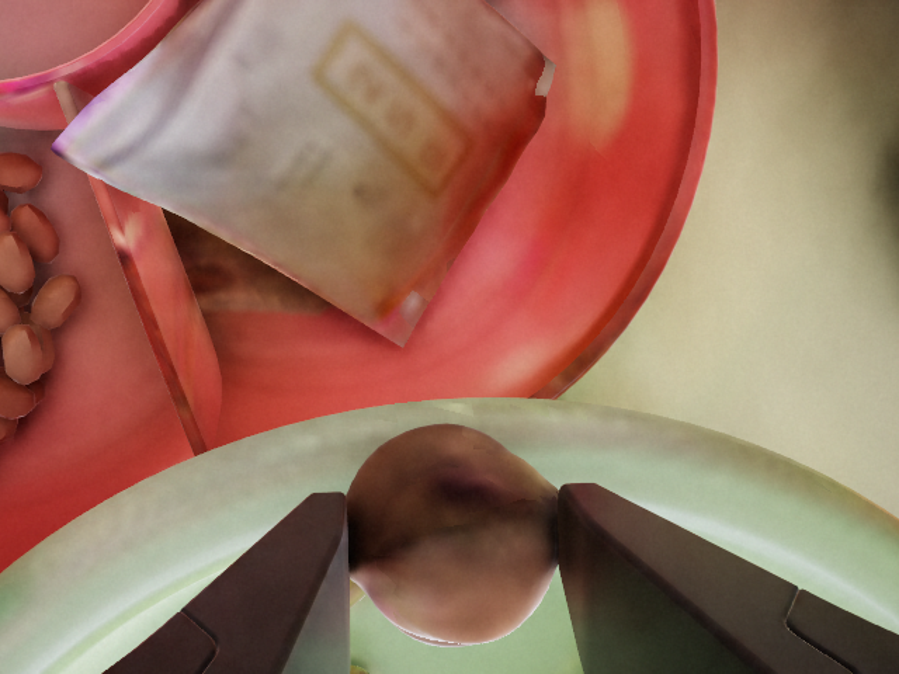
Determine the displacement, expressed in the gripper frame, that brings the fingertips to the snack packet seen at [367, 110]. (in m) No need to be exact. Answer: Move 0.01 m left, 0.04 m up and 0.08 m forward.
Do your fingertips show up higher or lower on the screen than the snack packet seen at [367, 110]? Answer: In the image, the fingertips appear lower than the snack packet seen at [367, 110].
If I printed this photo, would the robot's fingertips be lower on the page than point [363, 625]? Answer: No.
